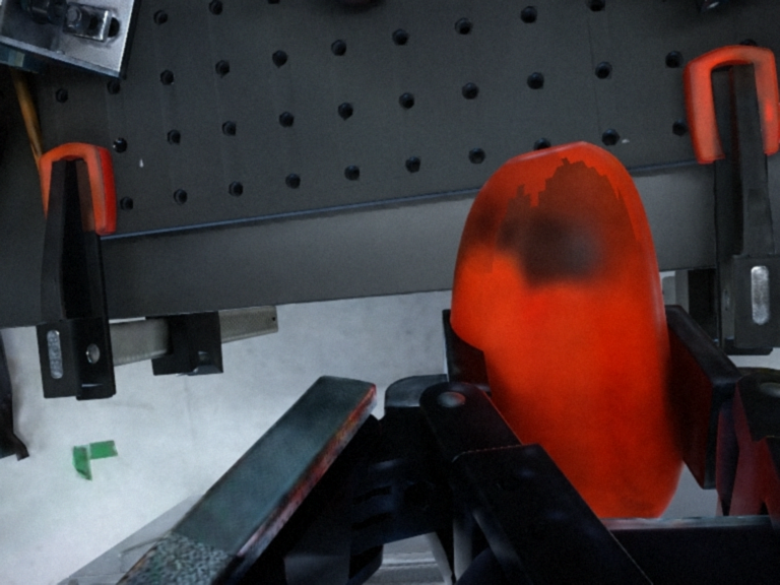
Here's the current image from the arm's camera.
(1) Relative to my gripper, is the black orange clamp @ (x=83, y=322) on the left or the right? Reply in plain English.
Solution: Compared with the jaws, the black orange clamp @ (x=83, y=322) is off to the left.
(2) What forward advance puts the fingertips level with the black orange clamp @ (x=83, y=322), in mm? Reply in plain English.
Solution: The gripper's remaining advance to be level with the black orange clamp @ (x=83, y=322) is 135 mm.
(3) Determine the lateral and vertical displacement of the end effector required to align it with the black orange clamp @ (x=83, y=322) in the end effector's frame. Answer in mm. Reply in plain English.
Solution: To center the black orange clamp @ (x=83, y=322) on the tool axis, the gripper moves 163 mm left and 59 mm down.
